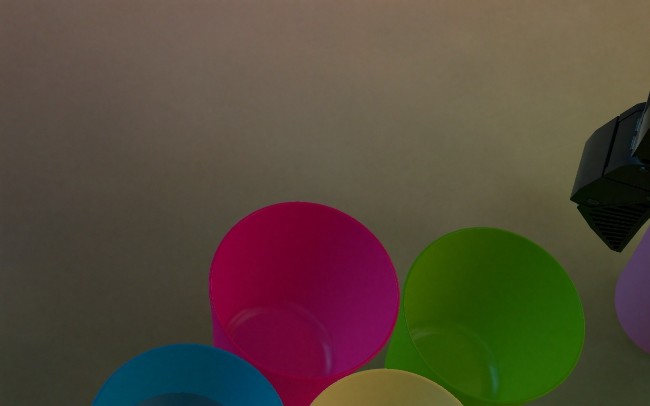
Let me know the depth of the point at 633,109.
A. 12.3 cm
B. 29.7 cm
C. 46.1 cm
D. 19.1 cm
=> C
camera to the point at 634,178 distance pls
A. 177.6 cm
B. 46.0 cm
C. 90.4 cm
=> B
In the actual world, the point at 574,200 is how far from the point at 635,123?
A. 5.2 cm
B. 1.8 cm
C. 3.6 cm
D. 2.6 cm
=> A
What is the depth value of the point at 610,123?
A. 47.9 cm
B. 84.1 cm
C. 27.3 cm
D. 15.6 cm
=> A
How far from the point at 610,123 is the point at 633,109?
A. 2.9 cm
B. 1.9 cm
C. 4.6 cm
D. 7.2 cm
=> B
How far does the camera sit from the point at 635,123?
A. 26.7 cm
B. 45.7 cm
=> B
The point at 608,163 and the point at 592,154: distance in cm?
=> 1.9 cm
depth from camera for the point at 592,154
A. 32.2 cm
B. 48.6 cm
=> B
